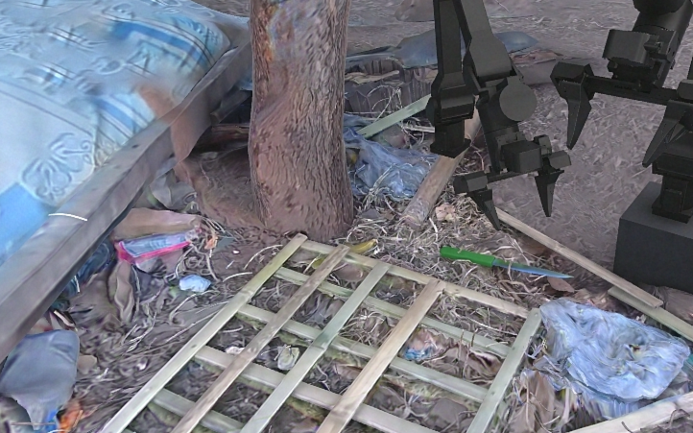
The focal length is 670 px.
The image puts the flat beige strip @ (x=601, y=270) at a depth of 1.14 m.
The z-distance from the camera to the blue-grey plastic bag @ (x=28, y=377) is 1.09 m.
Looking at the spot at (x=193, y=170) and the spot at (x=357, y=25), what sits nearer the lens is the spot at (x=193, y=170).
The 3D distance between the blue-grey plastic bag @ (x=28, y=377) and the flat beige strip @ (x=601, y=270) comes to 0.96 m.
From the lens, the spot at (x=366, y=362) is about 1.06 m away.
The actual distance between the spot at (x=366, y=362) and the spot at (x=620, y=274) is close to 0.49 m.
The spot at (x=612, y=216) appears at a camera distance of 1.32 m.
